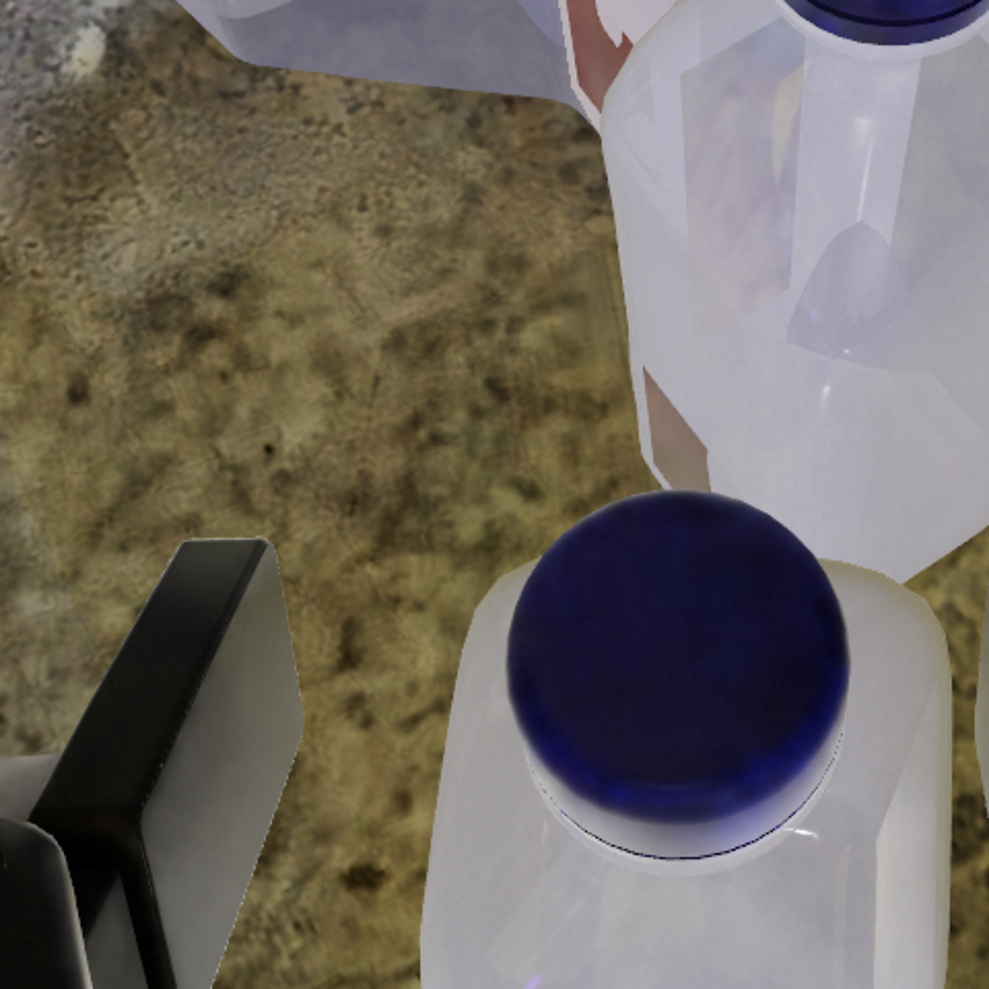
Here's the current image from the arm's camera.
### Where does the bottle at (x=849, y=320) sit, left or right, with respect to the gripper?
Measured against the claw, the bottle at (x=849, y=320) lies right.

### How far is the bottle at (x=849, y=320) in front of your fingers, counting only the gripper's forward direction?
Only counting the approach direction, the bottle at (x=849, y=320) is forward of the fingertip plane by 2.7 in.

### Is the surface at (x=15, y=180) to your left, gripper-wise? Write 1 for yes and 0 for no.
1

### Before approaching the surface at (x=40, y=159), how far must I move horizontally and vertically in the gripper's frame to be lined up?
To center the surface at (x=40, y=159) on the tool axis, the gripper moves 6.0 in to the left and 1.4 in down.

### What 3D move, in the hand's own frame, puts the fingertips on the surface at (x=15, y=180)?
The hand-frame displacement from the fingertips to the surface at (x=15, y=180) is 6.2 in to the left, 1.5 in down and 9.4 in forward.

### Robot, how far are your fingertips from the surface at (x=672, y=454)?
Measured from the fingertips, the surface at (x=672, y=454) is 6.1 in away.

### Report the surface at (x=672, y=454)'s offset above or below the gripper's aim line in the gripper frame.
The up/down move of the end effector in its own frame that lines it up with the surface at (x=672, y=454) is 2.4 in down.

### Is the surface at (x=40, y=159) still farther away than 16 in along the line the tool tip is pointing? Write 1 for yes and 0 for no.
0

